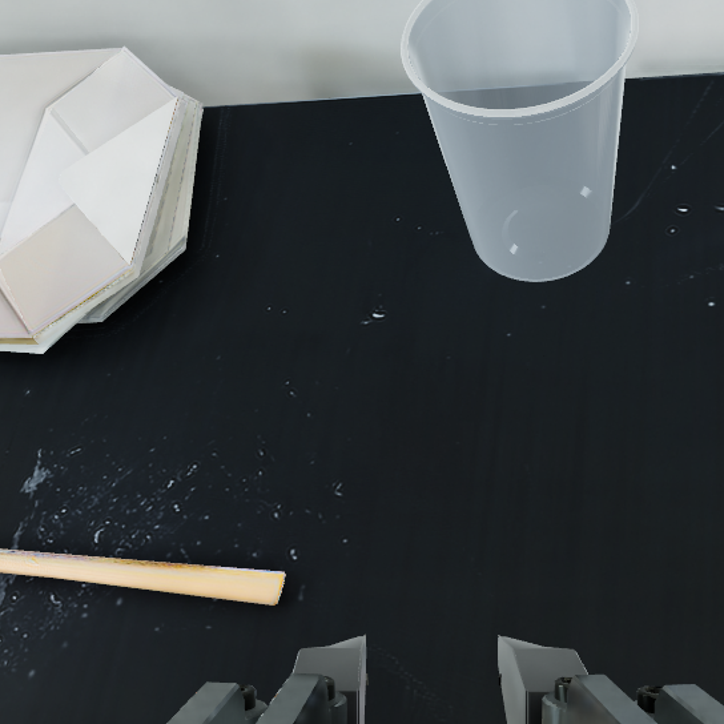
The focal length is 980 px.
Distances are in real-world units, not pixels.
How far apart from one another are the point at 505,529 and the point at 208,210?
22.6cm

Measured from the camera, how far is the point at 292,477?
0.398 metres

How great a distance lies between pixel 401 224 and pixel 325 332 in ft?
0.219

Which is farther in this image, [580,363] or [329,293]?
[329,293]

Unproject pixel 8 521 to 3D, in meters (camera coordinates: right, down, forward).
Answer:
(-0.150, 0.067, 0.414)

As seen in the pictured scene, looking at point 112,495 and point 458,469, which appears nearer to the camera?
point 458,469

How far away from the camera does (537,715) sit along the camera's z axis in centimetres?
16.5

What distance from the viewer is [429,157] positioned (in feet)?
1.573

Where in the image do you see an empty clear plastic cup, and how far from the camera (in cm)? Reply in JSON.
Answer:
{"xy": [514, 96], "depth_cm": 41.8}

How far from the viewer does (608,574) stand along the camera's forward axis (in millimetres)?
350

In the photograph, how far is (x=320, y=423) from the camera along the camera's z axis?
409 mm

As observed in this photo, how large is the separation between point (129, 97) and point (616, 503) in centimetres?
31.1

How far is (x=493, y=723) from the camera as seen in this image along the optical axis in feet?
1.083

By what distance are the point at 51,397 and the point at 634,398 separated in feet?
0.840

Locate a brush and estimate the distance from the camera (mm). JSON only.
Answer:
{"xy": [45, 567], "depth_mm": 390}

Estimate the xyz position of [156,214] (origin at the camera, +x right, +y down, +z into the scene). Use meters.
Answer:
(-0.097, -0.069, 0.464)

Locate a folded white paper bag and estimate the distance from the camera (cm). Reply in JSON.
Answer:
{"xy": [40, 171], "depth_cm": 48.2}

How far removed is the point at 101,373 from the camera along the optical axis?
0.447 m

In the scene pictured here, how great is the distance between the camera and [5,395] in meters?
0.451

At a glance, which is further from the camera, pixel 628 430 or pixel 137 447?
pixel 137 447
